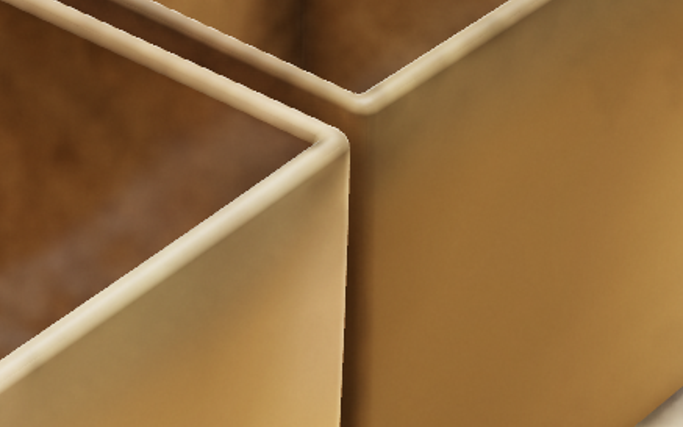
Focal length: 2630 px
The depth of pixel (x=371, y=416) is 40.6 cm.
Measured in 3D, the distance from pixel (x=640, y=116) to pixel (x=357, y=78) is 10.7 cm.
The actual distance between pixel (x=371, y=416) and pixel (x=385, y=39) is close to 13.3 cm.
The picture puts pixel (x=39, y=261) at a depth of 42.0 cm.
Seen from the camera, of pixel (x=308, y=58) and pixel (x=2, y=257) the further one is pixel (x=308, y=58).
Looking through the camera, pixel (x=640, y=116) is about 43.6 cm away.
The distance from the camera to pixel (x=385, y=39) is 52.2 cm.
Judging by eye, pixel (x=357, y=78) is 53.2 cm from the camera.
